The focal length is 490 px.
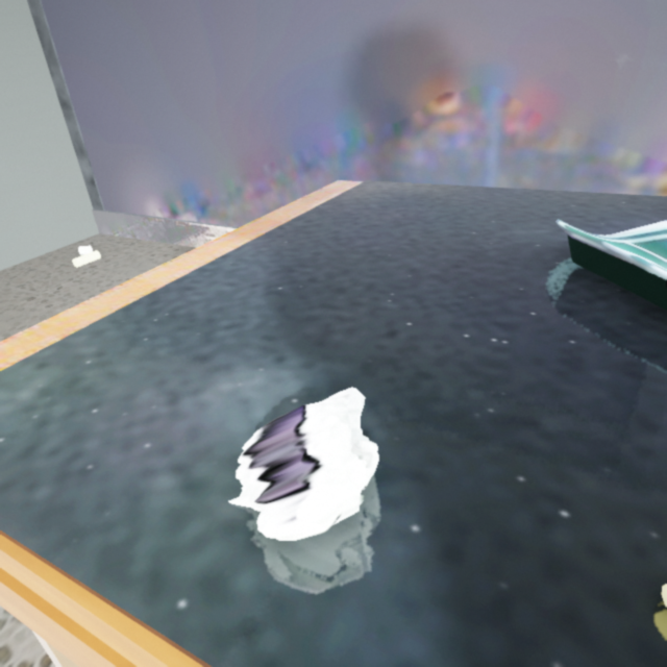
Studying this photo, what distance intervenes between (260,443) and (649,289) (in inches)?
12.66

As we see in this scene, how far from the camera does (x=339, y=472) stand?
0.206 metres

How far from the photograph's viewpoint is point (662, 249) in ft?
1.540

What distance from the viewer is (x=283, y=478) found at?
8.31 inches

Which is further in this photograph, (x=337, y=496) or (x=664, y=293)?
(x=664, y=293)

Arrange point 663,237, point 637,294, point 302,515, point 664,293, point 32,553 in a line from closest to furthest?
1. point 302,515
2. point 32,553
3. point 664,293
4. point 637,294
5. point 663,237

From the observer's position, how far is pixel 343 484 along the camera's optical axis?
0.673ft

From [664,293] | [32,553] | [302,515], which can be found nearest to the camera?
[302,515]

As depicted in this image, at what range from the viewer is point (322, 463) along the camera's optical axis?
207mm

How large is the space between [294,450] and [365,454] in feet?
0.123

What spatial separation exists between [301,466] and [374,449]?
0.043 metres

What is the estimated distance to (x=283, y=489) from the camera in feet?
0.680

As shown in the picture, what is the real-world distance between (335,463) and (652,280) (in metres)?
0.295

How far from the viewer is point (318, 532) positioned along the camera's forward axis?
0.668ft

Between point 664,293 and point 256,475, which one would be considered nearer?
point 256,475

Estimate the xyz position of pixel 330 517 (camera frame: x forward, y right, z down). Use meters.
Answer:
(0.203, -0.001, 0.077)

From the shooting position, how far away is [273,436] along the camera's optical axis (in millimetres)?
221

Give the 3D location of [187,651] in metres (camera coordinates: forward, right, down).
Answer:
(0.184, -0.055, 0.120)

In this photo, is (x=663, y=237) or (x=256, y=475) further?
(x=663, y=237)

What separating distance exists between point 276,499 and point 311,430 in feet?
0.106

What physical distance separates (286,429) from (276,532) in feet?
0.139

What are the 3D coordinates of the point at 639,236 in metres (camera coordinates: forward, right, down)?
(0.504, 0.316, -0.101)

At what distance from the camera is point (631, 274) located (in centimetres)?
38.0
